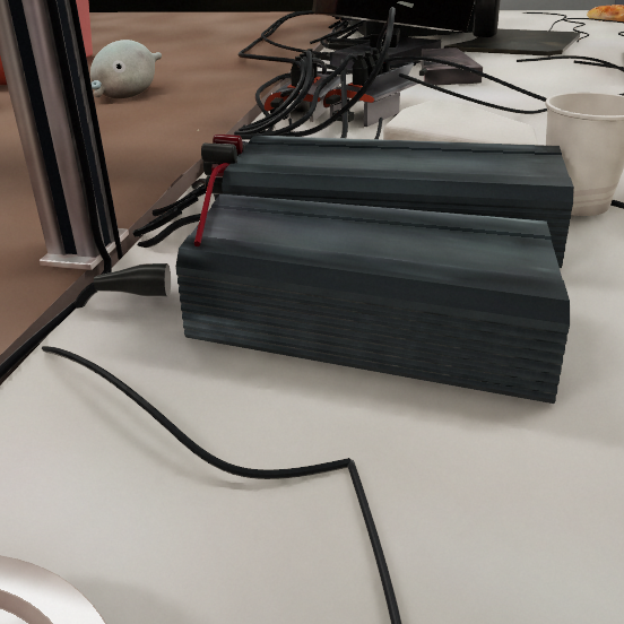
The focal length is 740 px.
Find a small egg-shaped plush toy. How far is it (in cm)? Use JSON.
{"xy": [115, 76], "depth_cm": 93.6}
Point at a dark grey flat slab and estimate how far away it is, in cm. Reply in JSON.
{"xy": [562, 40], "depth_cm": 119.6}
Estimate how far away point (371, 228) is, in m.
0.453
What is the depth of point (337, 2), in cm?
107.7
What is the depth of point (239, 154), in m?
0.585
